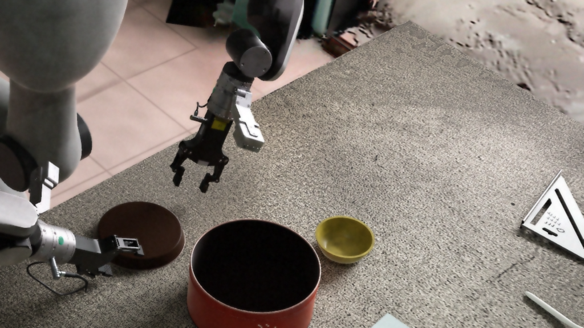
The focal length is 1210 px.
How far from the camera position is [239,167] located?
224.8 centimetres

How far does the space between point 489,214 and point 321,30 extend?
1.737 metres

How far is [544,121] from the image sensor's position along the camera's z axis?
247.7 cm

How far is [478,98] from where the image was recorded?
8.226ft

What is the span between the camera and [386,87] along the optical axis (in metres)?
2.495

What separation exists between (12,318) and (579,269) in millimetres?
988

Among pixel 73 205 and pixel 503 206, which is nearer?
pixel 73 205

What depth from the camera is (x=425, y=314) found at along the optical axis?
2025 mm

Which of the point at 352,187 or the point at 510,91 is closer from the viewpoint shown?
the point at 352,187

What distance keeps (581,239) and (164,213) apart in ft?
2.507

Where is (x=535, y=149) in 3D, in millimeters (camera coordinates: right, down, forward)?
(485, -29, 2402)

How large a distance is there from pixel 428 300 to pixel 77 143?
66.7cm

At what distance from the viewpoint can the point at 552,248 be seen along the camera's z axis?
218.8cm

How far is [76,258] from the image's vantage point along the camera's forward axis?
187.3 cm

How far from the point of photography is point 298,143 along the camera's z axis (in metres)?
2.323

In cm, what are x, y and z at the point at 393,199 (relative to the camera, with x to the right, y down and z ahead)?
(18.7, 6.6, 223.4)

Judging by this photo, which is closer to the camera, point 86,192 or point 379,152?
point 86,192
